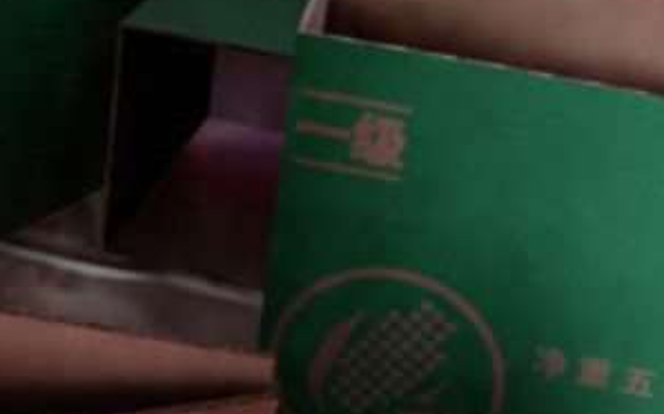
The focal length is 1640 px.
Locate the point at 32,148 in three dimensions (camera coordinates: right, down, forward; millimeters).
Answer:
(-200, -40, 1091)

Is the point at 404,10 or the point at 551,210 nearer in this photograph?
the point at 551,210

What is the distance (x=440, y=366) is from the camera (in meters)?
0.798

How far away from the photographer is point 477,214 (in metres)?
0.763

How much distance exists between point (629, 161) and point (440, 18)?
0.612ft

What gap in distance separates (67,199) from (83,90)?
0.081 metres

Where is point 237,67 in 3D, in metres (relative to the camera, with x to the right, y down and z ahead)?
(-0.075, -0.110, 1.304)

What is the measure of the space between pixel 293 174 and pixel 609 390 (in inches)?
7.17

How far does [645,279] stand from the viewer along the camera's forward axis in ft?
2.503

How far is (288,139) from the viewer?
761mm

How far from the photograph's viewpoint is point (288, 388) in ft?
2.677

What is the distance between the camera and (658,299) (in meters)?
0.766

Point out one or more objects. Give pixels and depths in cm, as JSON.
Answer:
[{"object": "green cardboard box", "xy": [500, 386], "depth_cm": 79.7}]

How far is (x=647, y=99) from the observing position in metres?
0.729

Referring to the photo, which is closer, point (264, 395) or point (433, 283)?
point (264, 395)

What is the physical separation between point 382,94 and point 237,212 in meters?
0.444

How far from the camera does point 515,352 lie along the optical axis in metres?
0.789

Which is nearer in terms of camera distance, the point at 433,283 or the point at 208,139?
the point at 433,283
